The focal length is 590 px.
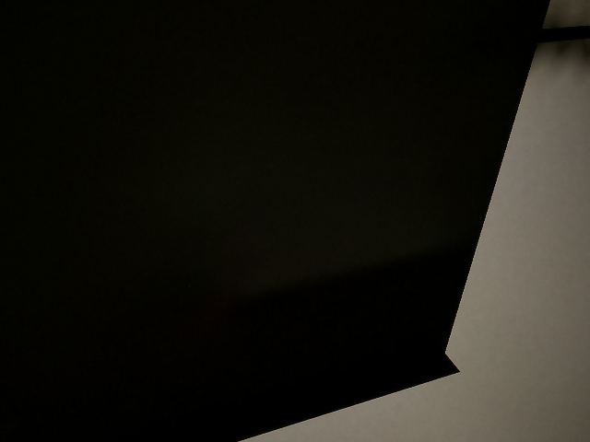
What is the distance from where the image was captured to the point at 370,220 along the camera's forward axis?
2.39 metres

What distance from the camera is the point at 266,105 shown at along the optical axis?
1.90 meters

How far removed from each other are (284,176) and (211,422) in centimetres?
126.9

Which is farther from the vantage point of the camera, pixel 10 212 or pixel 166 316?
pixel 166 316

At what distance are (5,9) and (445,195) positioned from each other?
1764mm

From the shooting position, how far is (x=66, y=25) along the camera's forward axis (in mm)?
1522

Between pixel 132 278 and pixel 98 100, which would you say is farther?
pixel 132 278

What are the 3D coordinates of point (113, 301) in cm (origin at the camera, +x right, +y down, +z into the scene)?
(-63.8, 28.4, 206.6)

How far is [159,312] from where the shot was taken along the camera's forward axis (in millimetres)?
2181

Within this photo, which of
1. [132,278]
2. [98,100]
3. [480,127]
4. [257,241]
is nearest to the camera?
[98,100]

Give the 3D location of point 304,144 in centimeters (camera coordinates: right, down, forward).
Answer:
(3.4, -26.8, 204.3)

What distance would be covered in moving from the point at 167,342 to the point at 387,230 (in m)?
1.00

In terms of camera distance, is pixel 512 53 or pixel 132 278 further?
pixel 512 53

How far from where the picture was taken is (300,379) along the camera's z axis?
2.77 metres

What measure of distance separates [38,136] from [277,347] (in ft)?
4.54

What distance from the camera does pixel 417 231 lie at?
2546 mm

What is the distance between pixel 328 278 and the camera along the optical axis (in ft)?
8.11

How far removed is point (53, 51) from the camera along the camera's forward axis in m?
1.54

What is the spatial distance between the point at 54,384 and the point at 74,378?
0.07m

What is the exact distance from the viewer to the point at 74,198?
179.2cm

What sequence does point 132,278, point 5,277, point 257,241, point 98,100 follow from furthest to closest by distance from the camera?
point 257,241
point 132,278
point 5,277
point 98,100

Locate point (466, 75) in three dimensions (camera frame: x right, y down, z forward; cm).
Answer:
(64.0, -54.4, 218.3)

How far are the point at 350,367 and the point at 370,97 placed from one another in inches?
56.38
